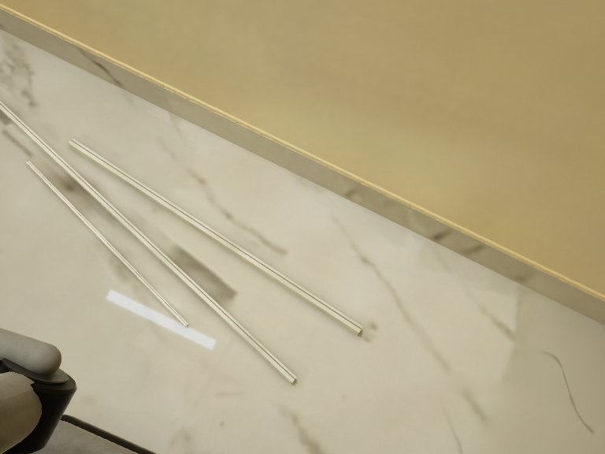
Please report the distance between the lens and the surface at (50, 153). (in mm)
1079mm
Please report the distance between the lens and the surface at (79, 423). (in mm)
727mm
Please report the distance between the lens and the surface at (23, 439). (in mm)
373mm
